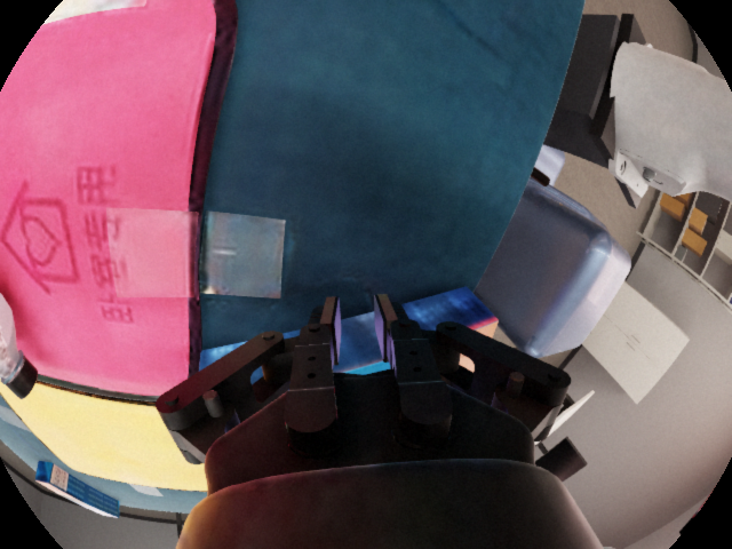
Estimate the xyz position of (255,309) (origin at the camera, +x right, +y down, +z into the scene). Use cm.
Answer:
(-6.9, 2.2, 16.7)

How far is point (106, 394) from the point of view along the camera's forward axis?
0.507 feet

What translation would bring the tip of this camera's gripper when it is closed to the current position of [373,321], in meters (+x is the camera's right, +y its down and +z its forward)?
(0.010, 0.010, 0.039)

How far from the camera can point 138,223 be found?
0.359 ft

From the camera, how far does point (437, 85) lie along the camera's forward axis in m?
0.126

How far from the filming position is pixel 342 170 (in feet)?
0.455

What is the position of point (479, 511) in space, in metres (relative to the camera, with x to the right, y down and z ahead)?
(0.011, 0.023, 0.019)

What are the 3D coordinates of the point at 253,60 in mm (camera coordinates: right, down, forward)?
(-50, -96, 93)

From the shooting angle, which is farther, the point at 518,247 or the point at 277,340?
the point at 518,247

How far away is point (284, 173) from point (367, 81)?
6.2 cm

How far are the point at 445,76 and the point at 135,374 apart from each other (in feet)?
0.953

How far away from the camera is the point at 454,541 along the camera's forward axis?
0.016 meters

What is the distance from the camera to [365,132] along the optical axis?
5.14 inches

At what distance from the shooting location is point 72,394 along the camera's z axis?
0.460 feet

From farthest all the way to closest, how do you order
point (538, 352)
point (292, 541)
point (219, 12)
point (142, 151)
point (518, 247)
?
point (518, 247) > point (538, 352) > point (142, 151) > point (219, 12) > point (292, 541)

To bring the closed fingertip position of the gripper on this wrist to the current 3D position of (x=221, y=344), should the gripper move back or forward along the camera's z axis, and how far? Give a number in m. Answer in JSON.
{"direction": "forward", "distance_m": 0.020}

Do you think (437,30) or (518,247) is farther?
(518,247)

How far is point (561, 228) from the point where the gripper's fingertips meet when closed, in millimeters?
303

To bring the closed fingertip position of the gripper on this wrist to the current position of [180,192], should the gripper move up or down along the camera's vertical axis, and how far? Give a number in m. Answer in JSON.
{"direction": "up", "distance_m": 0.063}

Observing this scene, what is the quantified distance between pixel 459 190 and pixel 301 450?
166mm

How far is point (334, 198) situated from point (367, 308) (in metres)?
0.085

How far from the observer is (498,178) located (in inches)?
6.83

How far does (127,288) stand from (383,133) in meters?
0.170

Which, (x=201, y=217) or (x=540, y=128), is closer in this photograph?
(x=201, y=217)

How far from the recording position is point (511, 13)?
0.345 feet

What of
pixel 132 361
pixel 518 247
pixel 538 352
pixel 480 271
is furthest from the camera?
pixel 518 247
